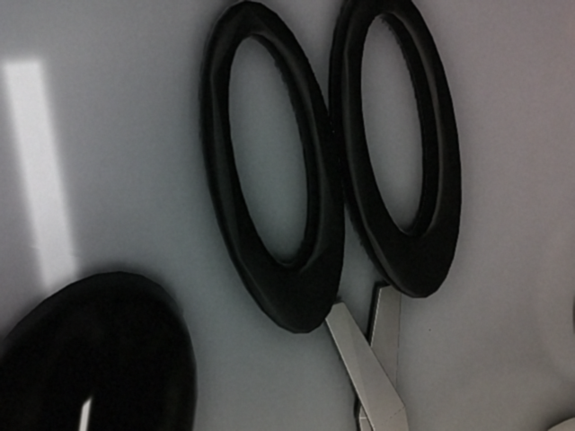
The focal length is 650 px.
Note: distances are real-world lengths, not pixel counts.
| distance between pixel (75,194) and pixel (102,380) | 0.046 meters |
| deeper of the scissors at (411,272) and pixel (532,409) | pixel (532,409) |
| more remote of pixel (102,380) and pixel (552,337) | pixel (552,337) |
